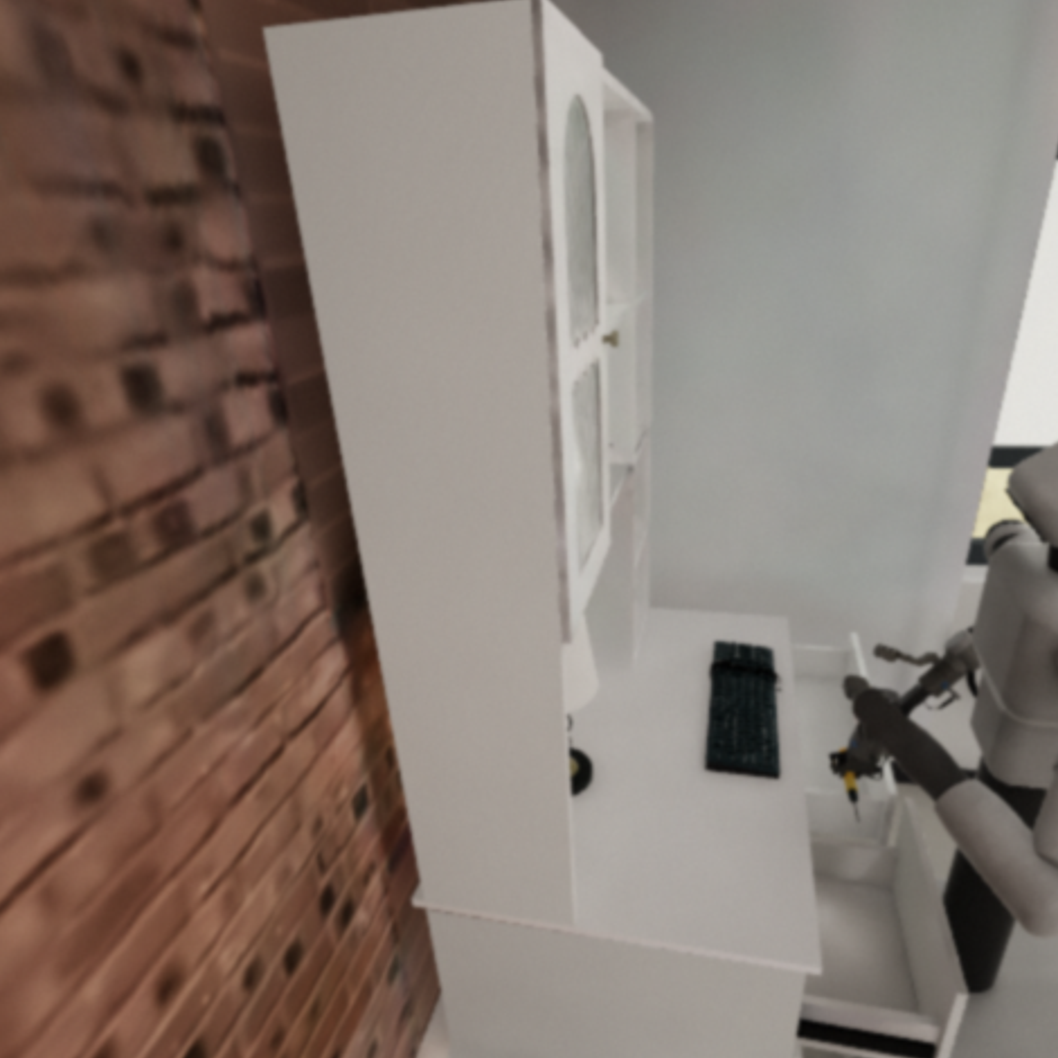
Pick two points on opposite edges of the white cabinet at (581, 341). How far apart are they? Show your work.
Actual size ≈ 63.4 cm
Opposite edges: (563, 15), (595, 582)
Size in pixels = √((595 - 563)² + (582 - 15)²) = 568 px
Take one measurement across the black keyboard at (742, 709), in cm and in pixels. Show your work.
Actual size ≈ 13.9 cm
Opposite edges: (709, 708), (776, 711)
Size in pixels = √((776 - 709)² + (711 - 708)²) = 67 px
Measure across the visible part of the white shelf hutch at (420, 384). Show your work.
Actual size ≈ 113.0 cm
Opposite edges: (397, 11), (453, 907)
Size in pixels = √((453 - 397)² + (907 - 11)²) = 898 px
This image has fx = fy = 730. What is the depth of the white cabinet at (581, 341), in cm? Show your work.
Distance = focal length × actual size / size in pixels = 730 × 63.4 / 568 = 81.5 cm
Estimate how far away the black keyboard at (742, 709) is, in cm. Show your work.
Distance = focal length × actual size / size in pixels = 730 × 13.9 / 67 = 151.4 cm
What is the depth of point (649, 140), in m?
1.50
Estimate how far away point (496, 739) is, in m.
0.99
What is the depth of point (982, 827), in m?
0.95
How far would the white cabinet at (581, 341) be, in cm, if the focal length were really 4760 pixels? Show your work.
Distance = focal length × actual size / size in pixels = 4760 × 63.4 / 568 = 531.3 cm
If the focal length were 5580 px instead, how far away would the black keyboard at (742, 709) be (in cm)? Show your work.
Distance = focal length × actual size / size in pixels = 5580 × 13.9 / 67 = 1157.6 cm
